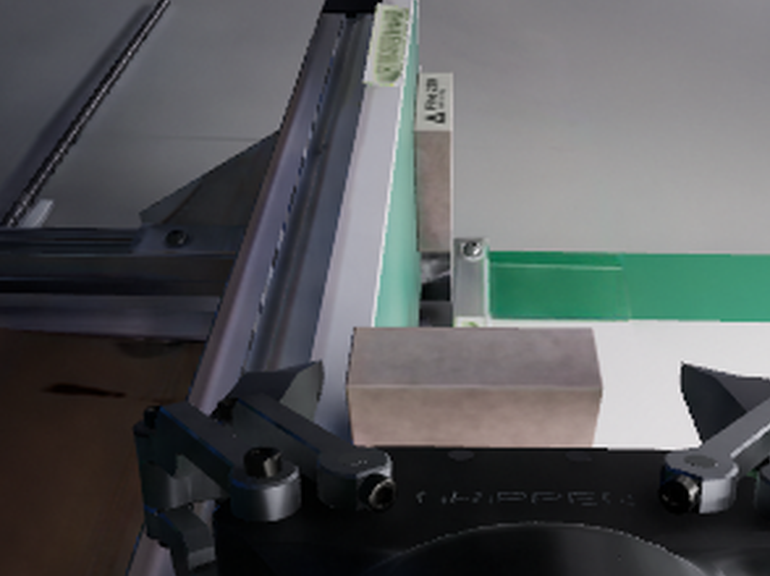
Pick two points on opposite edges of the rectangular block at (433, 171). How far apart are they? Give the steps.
Physical size ≈ 11.7 cm
Opposite edges: (433, 73), (433, 251)
Apparent size = 251 - 73 = 178 px
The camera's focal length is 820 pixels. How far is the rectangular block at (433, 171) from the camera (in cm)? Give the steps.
Depth = focal length · physical size / apparent size = 820 · 11.7 / 178 = 53.9 cm
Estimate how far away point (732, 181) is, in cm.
88.5
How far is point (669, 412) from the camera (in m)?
0.538
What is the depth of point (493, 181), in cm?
87.5
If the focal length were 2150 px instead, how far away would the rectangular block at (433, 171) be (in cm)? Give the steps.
Depth = focal length · physical size / apparent size = 2150 · 11.7 / 178 = 141.3 cm
